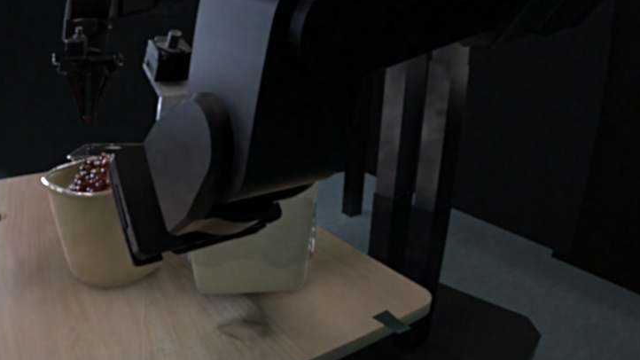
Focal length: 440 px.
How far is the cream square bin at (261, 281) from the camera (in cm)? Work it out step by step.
Actual size ≈ 13.2 cm
Edges: (195, 278), (305, 272)
Size in pixels = √((305 - 195)² + (278 - 272)²) = 110 px
Distance from the camera = focal length × actual size / size in pixels = 440 × 13.2 / 110 = 52.8 cm
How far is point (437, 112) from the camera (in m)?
0.784
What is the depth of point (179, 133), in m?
0.182
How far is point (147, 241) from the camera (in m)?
0.222
